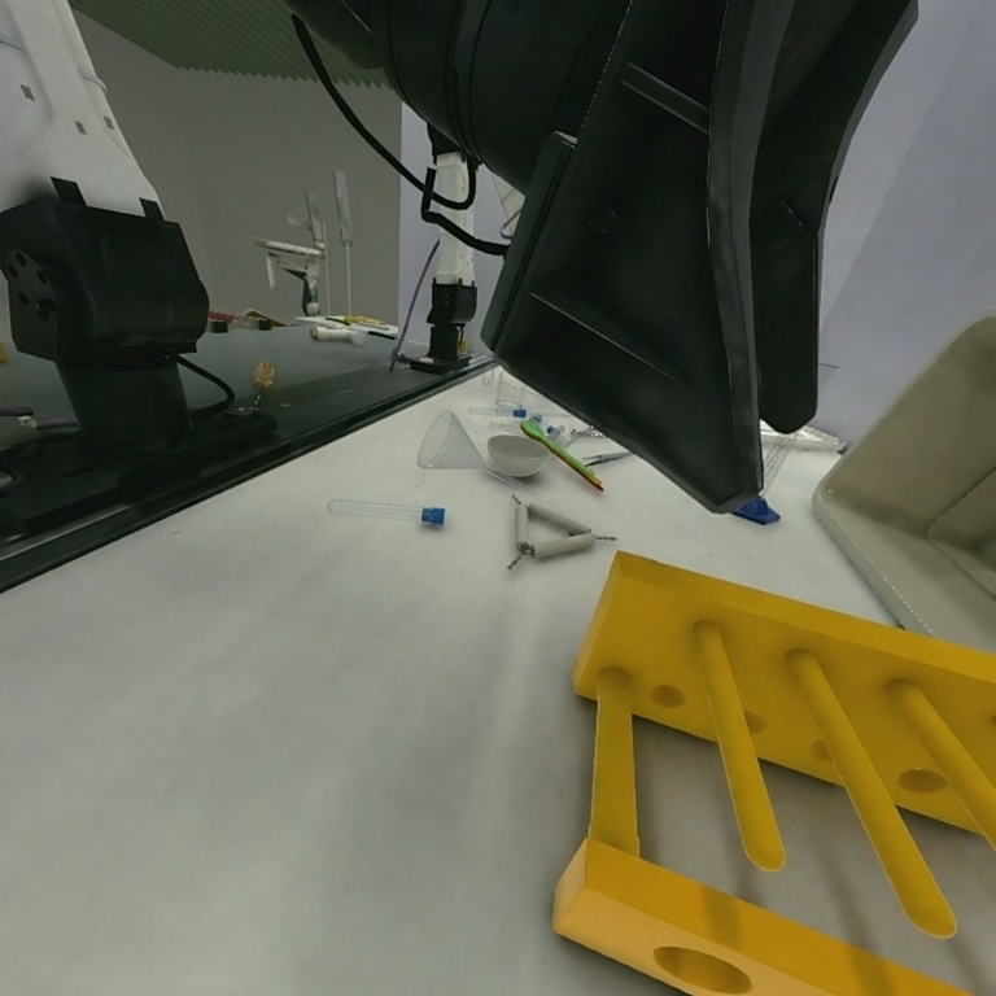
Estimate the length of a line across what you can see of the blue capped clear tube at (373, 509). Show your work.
True span ~ 7.5 cm
Edge pixels: (327, 505), (431, 515)
Apparent span = sqrt((431 - 327)**2 + (515 - 505)**2) = 104 px
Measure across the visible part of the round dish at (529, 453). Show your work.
True span ~ 6.5 cm
Edge pixels: (489, 455), (551, 455)
Apparent span = 551 - 489 = 62 px
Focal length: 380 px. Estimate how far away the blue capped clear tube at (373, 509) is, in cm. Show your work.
Distance from the camera = focal length * true span / apparent span = 380 * 7.5 / 104 = 27.4 cm
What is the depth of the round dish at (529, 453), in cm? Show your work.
Distance from the camera = focal length * true span / apparent span = 380 * 6.5 / 62 = 39.8 cm
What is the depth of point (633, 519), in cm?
34.5
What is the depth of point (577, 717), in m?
0.170
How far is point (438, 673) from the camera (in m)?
0.179
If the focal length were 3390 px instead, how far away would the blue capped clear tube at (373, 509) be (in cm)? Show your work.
Distance from the camera = focal length * true span / apparent span = 3390 * 7.5 / 104 = 244.5 cm
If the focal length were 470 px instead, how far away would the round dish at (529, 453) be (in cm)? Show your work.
Distance from the camera = focal length * true span / apparent span = 470 * 6.5 / 62 = 49.3 cm
